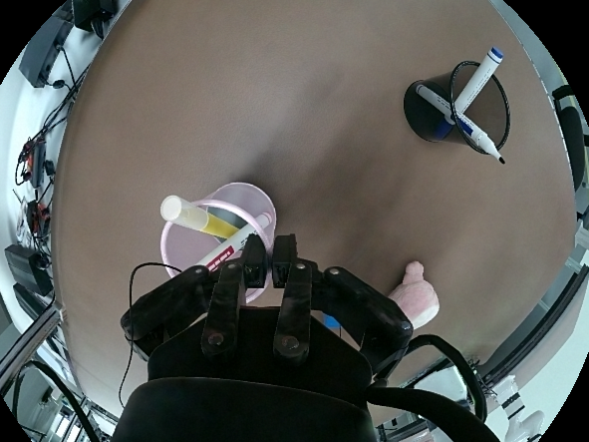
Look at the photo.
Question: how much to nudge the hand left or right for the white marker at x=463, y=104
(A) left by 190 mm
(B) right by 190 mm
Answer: (B) right by 190 mm

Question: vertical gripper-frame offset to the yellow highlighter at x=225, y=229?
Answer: up by 11 mm

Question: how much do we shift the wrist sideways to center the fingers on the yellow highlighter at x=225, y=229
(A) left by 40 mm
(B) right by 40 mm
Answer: (A) left by 40 mm

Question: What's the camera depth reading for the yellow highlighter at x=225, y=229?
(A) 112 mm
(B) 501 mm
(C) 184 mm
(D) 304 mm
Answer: (C) 184 mm

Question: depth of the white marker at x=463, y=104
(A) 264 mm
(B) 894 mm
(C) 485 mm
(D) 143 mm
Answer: (D) 143 mm

